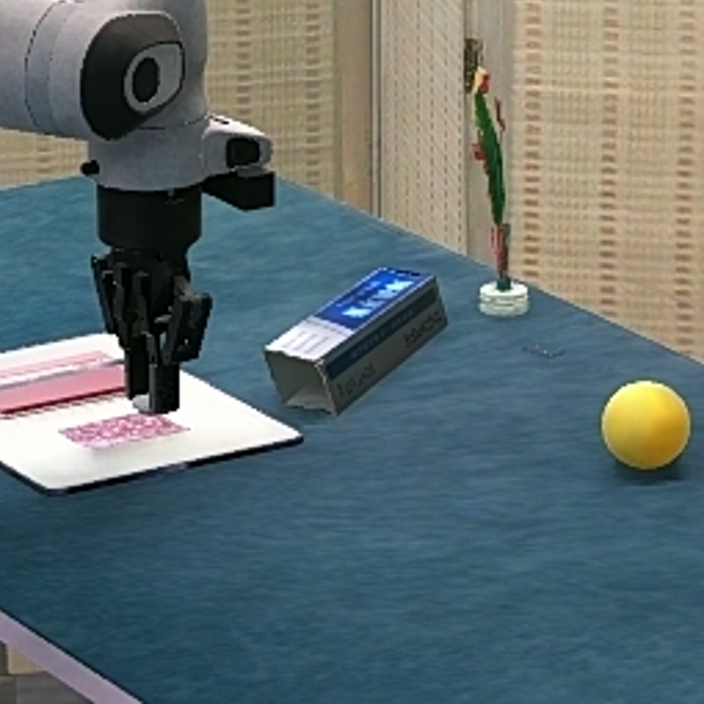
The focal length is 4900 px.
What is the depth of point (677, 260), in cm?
427.6
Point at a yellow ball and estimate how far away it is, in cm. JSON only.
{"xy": [661, 426], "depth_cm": 350.1}
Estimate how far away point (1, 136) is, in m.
4.792
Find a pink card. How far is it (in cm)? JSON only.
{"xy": [92, 434], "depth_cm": 362.7}
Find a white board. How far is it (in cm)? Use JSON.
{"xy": [205, 409], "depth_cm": 367.4}
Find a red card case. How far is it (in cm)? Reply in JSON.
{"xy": [114, 382], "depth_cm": 371.8}
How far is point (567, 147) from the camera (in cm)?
428.7
